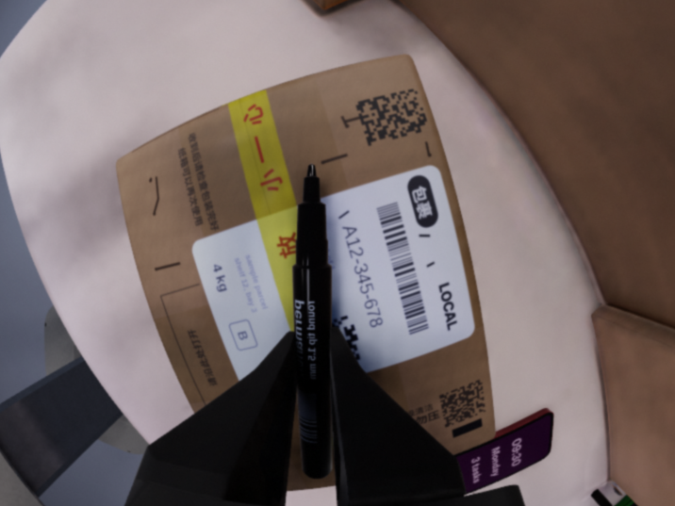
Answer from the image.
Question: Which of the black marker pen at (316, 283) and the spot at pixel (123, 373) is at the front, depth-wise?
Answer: The black marker pen at (316, 283).

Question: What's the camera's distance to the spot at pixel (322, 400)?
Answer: 4.4 inches.

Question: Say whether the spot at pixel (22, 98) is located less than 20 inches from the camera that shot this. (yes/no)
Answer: Yes.

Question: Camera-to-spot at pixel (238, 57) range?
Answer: 8.3 inches.

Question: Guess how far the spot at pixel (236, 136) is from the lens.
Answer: 4.6 inches.

